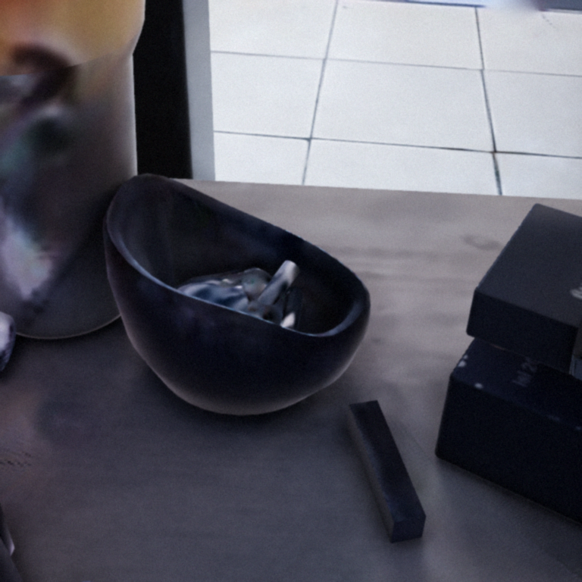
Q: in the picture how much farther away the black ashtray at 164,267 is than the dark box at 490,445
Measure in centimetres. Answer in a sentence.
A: The black ashtray at 164,267 is more remote from the camera than the dark box at 490,445 by 5.2 cm.
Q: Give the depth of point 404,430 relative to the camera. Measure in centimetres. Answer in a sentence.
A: Point 404,430 has a depth from the camera of 29.9 cm.
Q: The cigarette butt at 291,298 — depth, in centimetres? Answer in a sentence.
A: Measured from the camera, the cigarette butt at 291,298 is 32.1 cm away.
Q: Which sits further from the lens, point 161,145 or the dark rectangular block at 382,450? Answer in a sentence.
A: Given the dark rectangular block at 382,450 and point 161,145, the farther one from the lens is point 161,145.
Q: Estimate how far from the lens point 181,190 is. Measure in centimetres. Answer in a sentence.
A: Point 181,190 has a depth from the camera of 32.0 cm.
